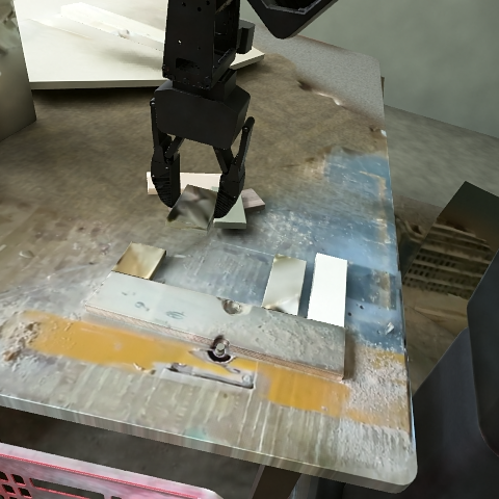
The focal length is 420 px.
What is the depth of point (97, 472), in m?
0.48
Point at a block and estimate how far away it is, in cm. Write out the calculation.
Position in the image: (194, 215)
Edges: (174, 204), (213, 214)
Size in pixels = sqrt((213 - 174)**2 + (214 - 204)**2) = 40 px
Physical size ~ 4.6 cm
Distance = focal length * physical size / size in pixels = 420 * 4.6 / 40 = 48.3 cm
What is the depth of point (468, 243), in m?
1.49
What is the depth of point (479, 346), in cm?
47.9
